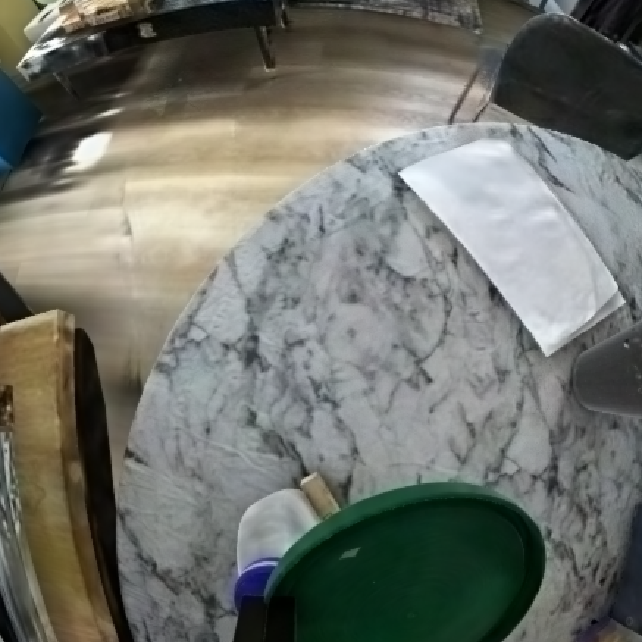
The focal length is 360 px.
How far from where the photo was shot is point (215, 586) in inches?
9.72

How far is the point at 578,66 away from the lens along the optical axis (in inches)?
19.23

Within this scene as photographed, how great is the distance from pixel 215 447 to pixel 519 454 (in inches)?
10.53

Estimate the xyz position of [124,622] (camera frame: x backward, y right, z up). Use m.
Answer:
(-0.254, -0.219, -0.326)

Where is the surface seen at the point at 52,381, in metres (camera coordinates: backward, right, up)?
(-0.244, -0.228, -0.044)

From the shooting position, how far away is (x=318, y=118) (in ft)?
4.185

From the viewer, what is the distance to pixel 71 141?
1330 mm

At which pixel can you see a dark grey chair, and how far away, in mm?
(581, 96), 558 mm

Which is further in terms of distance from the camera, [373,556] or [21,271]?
[21,271]

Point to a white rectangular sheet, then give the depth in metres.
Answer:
(473, 209), 0.326 metres

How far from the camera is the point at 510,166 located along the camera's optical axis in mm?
341

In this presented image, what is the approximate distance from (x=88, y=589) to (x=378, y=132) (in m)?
1.479

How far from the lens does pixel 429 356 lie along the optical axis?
0.967ft

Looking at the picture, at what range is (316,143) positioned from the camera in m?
1.241

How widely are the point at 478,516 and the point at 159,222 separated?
1.325 m

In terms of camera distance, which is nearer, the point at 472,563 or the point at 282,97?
the point at 472,563

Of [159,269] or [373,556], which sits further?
[159,269]

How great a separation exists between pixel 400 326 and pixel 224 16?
1.434 meters

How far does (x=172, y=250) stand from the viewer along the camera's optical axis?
1.146 m

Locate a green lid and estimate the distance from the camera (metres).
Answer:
(434, 583), 0.076 metres
